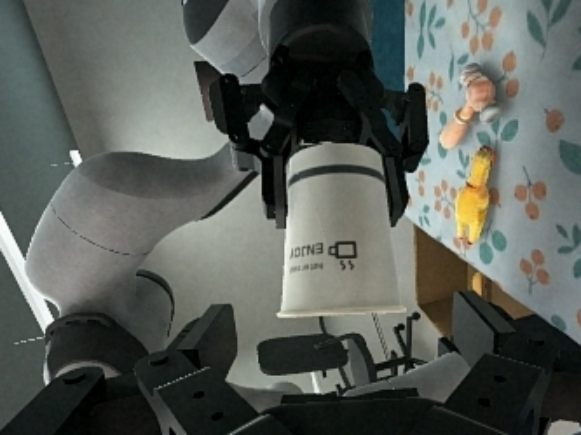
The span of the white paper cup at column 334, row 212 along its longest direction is 3.4 inches.
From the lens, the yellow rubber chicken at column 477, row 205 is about 20.3 inches away.
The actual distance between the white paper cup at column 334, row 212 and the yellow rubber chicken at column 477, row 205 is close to 15.4 inches.
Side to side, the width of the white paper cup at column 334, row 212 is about 2.1 inches.
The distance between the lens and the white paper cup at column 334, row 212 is 7.1 inches.
